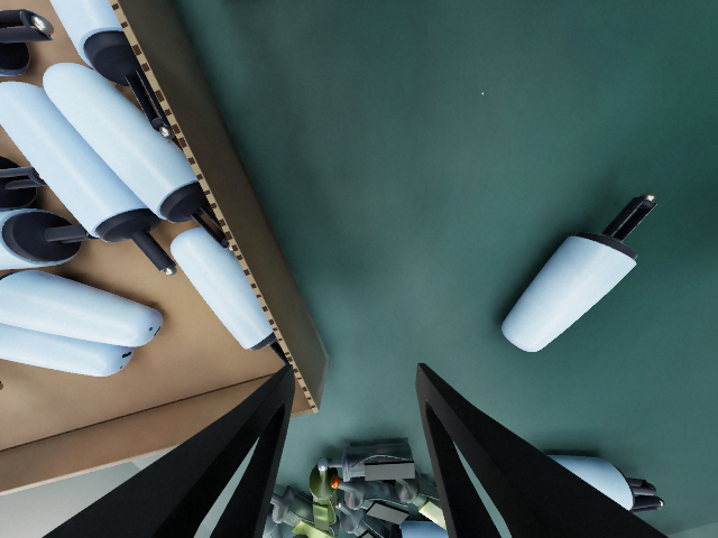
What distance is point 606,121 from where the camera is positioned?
15.8 cm

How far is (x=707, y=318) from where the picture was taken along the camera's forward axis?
20.1cm

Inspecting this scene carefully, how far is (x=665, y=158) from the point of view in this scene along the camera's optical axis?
165mm

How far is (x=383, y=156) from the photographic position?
0.166 m

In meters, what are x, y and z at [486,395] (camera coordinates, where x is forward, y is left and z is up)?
(0.227, -0.128, -0.127)

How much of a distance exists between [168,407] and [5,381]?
163mm

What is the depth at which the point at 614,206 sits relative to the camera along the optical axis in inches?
6.88

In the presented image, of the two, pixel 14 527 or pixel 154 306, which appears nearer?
pixel 154 306

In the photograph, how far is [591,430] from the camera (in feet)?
0.787

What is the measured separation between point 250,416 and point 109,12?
0.199 metres

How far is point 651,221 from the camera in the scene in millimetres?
178

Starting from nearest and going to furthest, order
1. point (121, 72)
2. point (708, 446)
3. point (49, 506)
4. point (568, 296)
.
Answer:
point (121, 72) → point (568, 296) → point (708, 446) → point (49, 506)

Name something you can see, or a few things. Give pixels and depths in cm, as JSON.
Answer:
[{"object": "blue-grey cylinder", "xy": [384, 461], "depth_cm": 22.6}]

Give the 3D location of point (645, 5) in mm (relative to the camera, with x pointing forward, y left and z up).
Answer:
(140, -178, 164)

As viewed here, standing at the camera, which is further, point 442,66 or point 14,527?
point 14,527

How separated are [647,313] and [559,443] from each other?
0.161m

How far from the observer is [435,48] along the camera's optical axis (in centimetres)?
14.7

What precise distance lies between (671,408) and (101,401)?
580 mm
